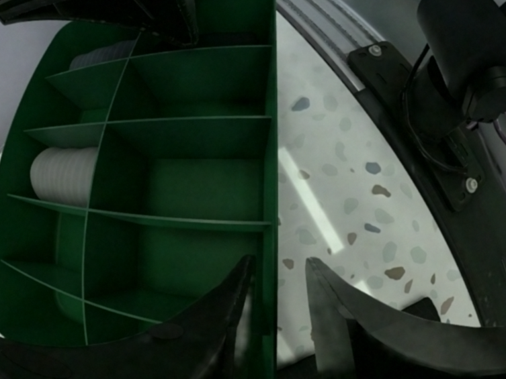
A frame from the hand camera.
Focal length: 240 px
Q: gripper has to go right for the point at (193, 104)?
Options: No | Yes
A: No
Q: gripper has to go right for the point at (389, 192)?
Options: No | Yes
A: Yes
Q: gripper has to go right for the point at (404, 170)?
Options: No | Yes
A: Yes
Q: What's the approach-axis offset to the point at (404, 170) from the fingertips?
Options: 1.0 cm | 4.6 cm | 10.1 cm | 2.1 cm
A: 10.1 cm
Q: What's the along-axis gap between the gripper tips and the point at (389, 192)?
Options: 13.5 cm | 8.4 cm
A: 8.4 cm
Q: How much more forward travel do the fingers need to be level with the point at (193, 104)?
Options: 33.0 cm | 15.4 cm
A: 15.4 cm
